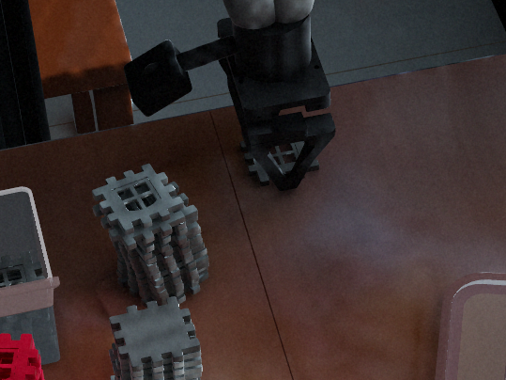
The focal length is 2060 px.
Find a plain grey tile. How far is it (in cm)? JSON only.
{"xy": [151, 325], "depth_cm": 139.4}
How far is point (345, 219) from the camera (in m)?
1.563
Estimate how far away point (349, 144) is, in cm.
161.3
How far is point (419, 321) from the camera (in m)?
1.496
